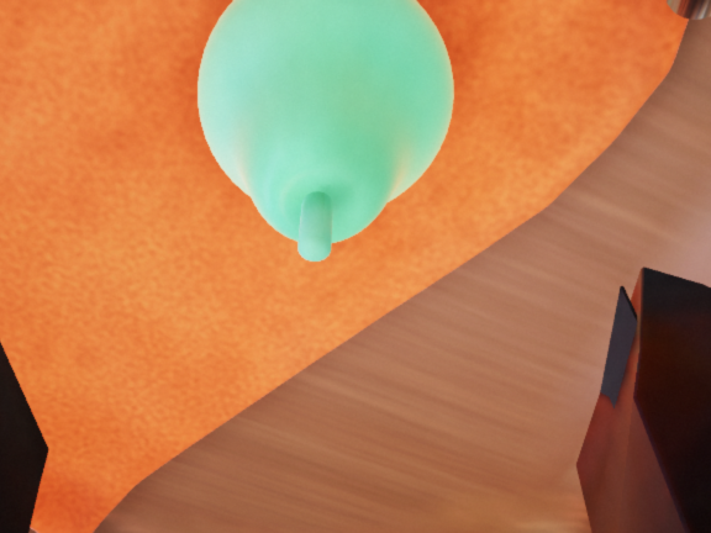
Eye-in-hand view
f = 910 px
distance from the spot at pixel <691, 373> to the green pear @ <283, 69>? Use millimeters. 78
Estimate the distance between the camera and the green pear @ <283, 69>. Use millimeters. 126
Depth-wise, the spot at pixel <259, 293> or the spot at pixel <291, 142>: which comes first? spot at pixel <291, 142>
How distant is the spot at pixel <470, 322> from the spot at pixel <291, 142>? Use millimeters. 92
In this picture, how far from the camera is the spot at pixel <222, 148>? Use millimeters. 139
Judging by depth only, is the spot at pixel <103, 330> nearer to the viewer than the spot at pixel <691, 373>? No
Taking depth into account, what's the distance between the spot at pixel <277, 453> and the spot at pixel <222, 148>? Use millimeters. 105
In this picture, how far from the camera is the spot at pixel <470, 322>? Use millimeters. 199
